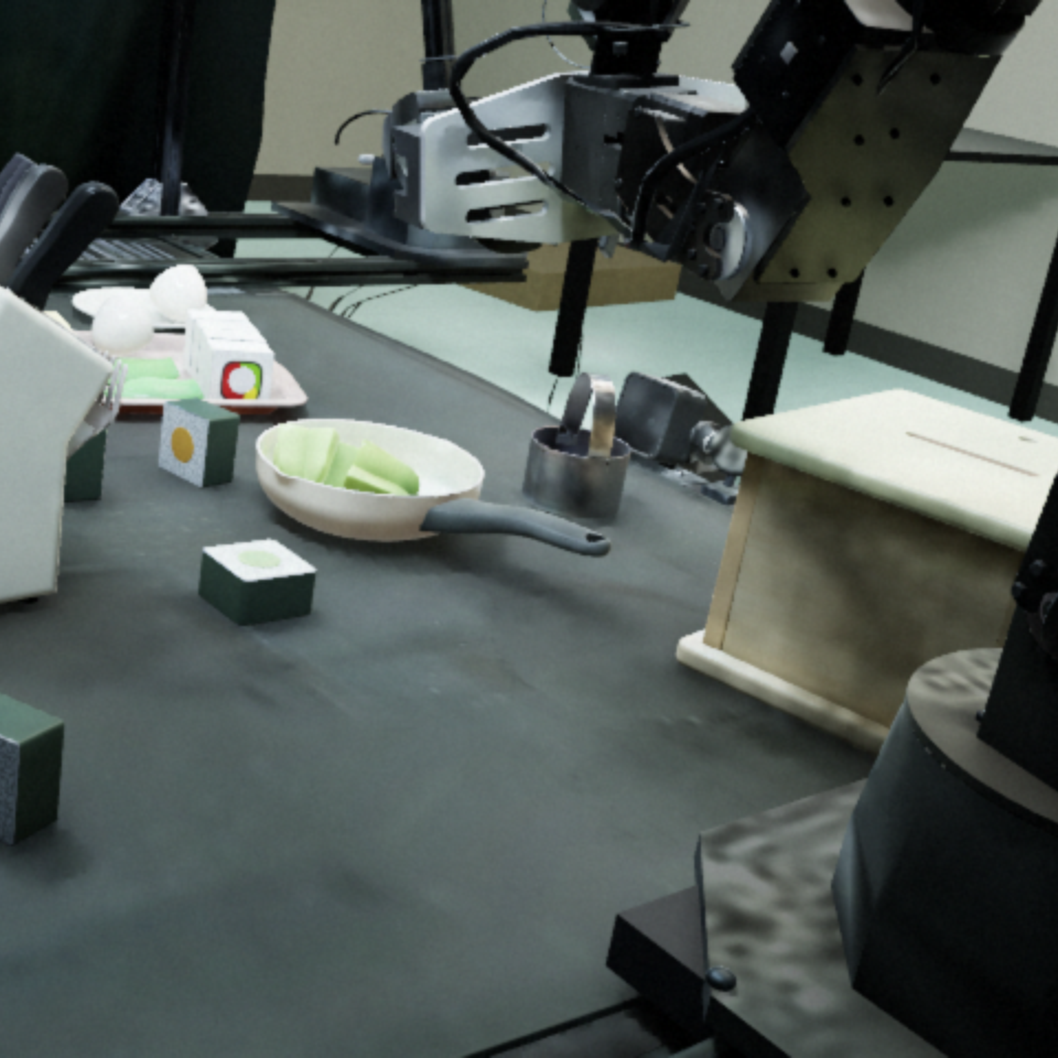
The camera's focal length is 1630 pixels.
1. Tell me how long the small grey biscuit cutter is, end to end. (Unit: mm) Digits only.
77
2. The small grey biscuit cutter: how wide, in mm? Digits only.
55
3. Please report the distance between the lens and the frying pan at (452, 483). (Unit: mm) Digits only.
856
4. How far is the small grey biscuit cutter at (574, 466) away from the frying pan at (452, 483), in mm? Digits only.
66
